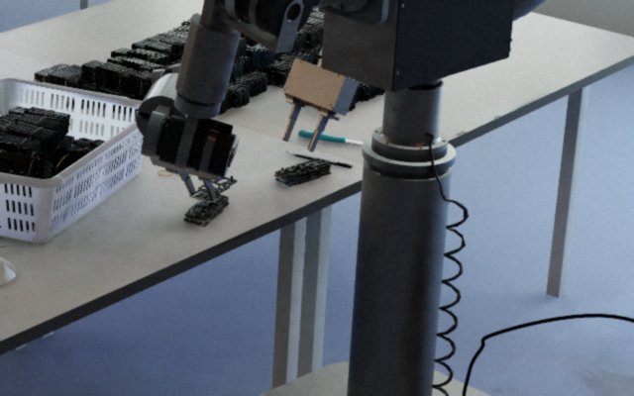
Question: what is distance of the white plastic basket at pixel (41, 189) to the camera
I need it in m.
Answer: 3.30 meters

Question: is the spot at (385, 60) closer than 2 meters to the camera
Reply YES or NO.
Answer: NO

Question: depth of the spot at (342, 22)
I need it in m.
Answer: 3.12 meters

